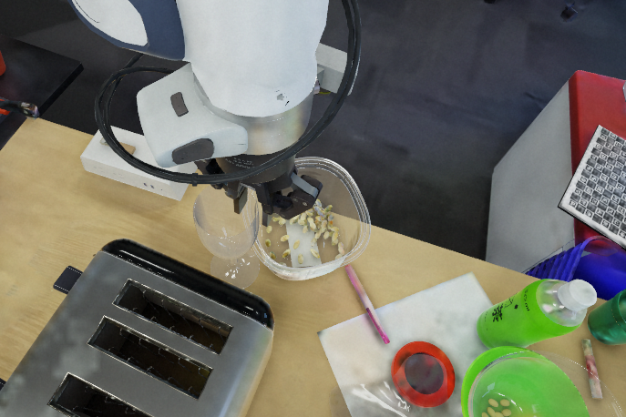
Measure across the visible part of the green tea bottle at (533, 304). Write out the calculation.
Real size ~ 7.0 cm
Opposite edges: (527, 285), (545, 339)
Size in the image = sqrt((545 - 527)**2 + (339 - 285)**2) = 57 px
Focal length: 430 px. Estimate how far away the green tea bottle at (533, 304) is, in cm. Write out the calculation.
Depth = focal length * real size / size in the image = 430 * 7.0 / 57 = 52.8 cm
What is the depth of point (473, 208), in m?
1.62
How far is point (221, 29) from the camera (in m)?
0.23
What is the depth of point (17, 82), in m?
0.91
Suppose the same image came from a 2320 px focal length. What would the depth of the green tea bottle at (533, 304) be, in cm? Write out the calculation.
Depth = focal length * real size / size in the image = 2320 * 7.0 / 57 = 284.9 cm
